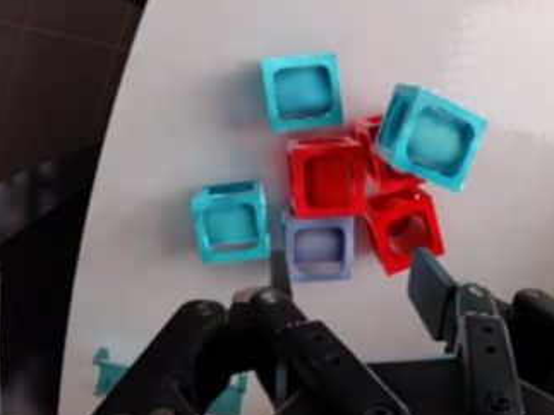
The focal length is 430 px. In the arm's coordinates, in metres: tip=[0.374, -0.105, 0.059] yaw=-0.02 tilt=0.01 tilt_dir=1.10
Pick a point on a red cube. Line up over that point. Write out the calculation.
Red cube: pixel (331, 162)
Where the gripper would land: (317, 197)
Offset right in the image: about 0.009 m
Offset up in the image: about 0.023 m
Image right, in the arm's axes = (cos(yaw), sin(yaw)) = (cos(-0.02), sin(-0.02)) = (1.000, -0.020)
Image up, in the arm's axes = (-sin(yaw), cos(yaw)) = (0.020, 1.000)
Move = offset right * image right + offset up * image up = 0.009 * (1.000, -0.020) + 0.023 * (0.020, 1.000) = (0.009, 0.023) m
Goal = tip + move = (0.374, -0.105) + (0.009, 0.023) = (0.383, -0.082) m
Length of the move = sqrt(0.009^2 + 0.023^2) = 0.025 m
Lined up before moving (within 0.02 m)? 0.025 >= 0.02, so no
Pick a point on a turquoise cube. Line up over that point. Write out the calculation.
Turquoise cube: pixel (426, 120)
Where the gripper would land: (317, 197)
Offset right in the image: about 0.053 m
Offset up in the image: about 0.055 m
Image right, in the arm's axes = (cos(yaw), sin(yaw)) = (cos(-0.02), sin(-0.02)) = (1.000, -0.020)
Image up, in the arm's axes = (-sin(yaw), cos(yaw)) = (0.020, 1.000)
Move = offset right * image right + offset up * image up = 0.053 * (1.000, -0.020) + 0.055 * (0.020, 1.000) = (0.054, 0.054) m
Goal = tip + move = (0.374, -0.105) + (0.054, 0.054) = (0.428, -0.051) m
Length of the move = sqrt(0.054^2 + 0.054^2) = 0.076 m
Lined up before moving (within 0.02 m)? 0.076 >= 0.02, so no
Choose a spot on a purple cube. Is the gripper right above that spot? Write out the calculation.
Purple cube: pixel (302, 244)
Where the gripper would land: (317, 197)
Offset right in the image: about -0.009 m
Offset up in the image: about -0.032 m
Image right, in the arm's axes = (cos(yaw), sin(yaw)) = (cos(-0.02), sin(-0.02)) = (1.000, -0.020)
Image up, in the arm's axes = (-sin(yaw), cos(yaw)) = (0.020, 1.000)
Move = offset right * image right + offset up * image up = -0.009 * (1.000, -0.020) + (-0.032) * (0.020, 1.000) = (-0.010, -0.032) m
Goal = tip + move = (0.374, -0.105) + (-0.010, -0.032) = (0.364, -0.137) m
Length of the move = sqrt((-0.010)^2 + (-0.032)^2) = 0.034 m
Lined up (within 0.02 m)? 0.034 >= 0.02, so no
